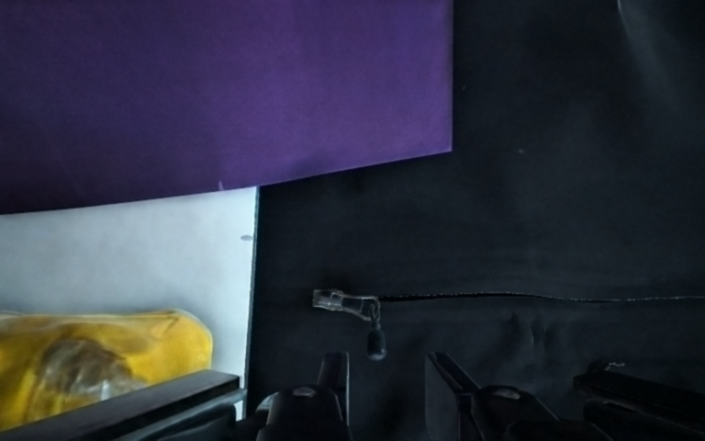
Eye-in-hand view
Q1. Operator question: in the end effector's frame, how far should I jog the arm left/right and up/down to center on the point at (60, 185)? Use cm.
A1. Left 12.7 centimeters / up 6.7 centimeters.

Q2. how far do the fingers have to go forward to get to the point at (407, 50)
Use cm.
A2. About 2.7 centimeters.

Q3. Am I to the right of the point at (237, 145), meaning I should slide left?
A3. Yes.

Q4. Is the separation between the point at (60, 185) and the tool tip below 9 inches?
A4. Yes.

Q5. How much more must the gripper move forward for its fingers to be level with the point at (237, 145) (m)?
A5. About 0.030 meters.

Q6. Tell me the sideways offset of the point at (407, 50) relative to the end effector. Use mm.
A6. Right 12 millimeters.

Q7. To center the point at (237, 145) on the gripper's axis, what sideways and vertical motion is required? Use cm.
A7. Left 5.6 centimeters / up 8.2 centimeters.

